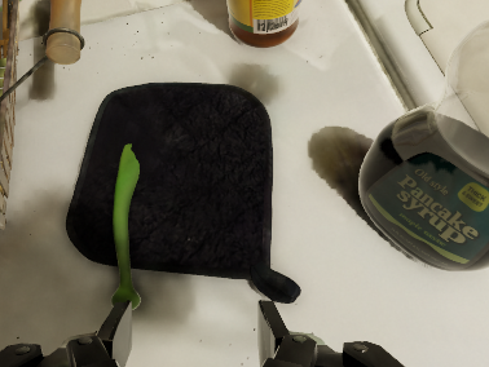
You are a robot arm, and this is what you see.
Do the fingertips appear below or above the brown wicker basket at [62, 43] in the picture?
below
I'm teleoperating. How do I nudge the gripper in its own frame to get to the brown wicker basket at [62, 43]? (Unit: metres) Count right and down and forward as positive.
[-0.073, -0.132, 0.045]
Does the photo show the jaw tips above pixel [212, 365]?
yes
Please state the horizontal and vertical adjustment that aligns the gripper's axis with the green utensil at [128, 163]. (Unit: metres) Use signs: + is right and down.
[-0.054, -0.060]
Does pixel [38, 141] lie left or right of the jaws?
left
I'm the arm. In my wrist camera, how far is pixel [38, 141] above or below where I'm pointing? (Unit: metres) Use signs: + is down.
-0.077
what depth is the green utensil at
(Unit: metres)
0.336
